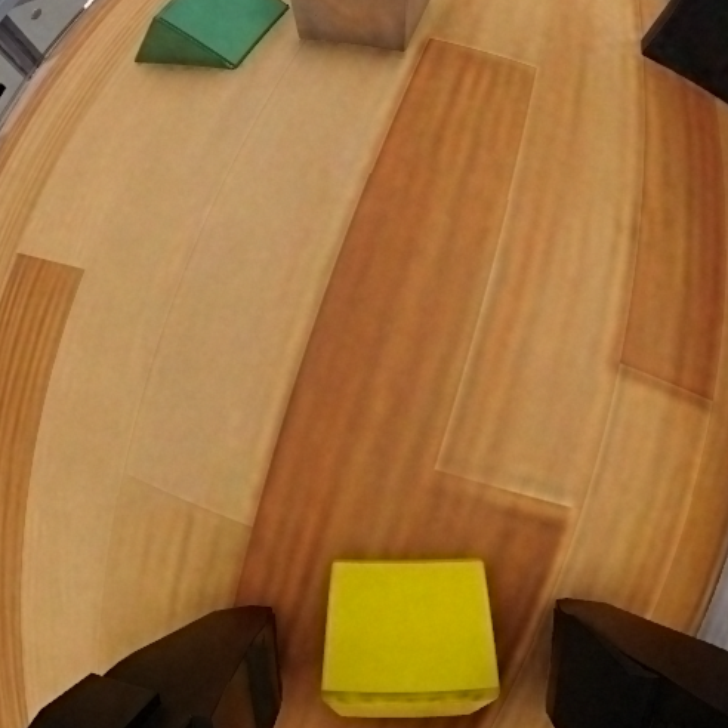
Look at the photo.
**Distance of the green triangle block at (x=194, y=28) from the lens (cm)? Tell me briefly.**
Roughly 8.3 cm from the viewpoint.

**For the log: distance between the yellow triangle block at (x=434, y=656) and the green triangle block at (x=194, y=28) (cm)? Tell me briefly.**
Around 14.7 cm.

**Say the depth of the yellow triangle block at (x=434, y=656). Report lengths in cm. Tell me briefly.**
Around 5.9 cm.

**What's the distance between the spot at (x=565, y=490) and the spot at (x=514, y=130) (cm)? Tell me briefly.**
Somewhere around 8.0 cm.

